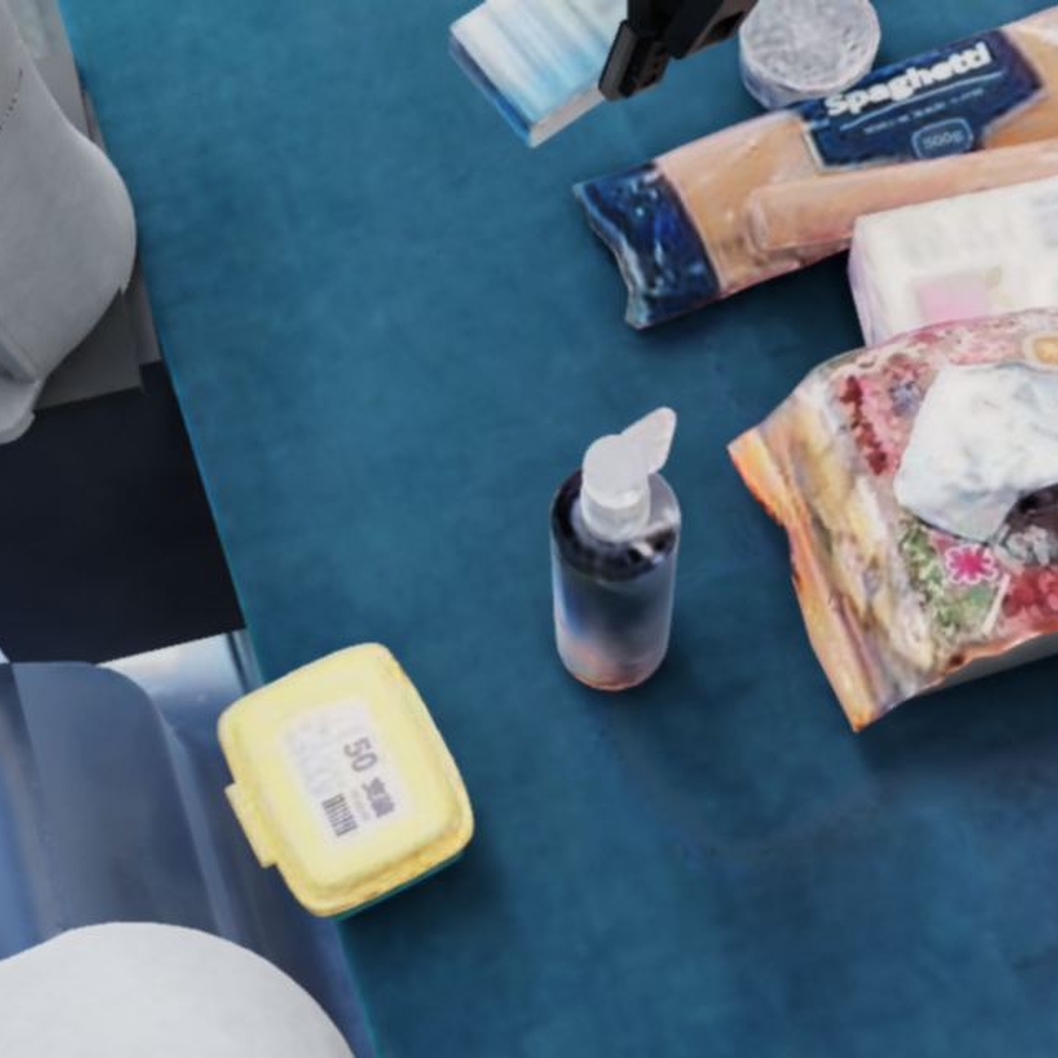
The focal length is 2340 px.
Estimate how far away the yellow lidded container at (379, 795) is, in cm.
89.2
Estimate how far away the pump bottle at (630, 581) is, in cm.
88.2
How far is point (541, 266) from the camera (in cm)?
101.4
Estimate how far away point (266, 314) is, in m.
1.006
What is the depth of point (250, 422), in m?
0.987
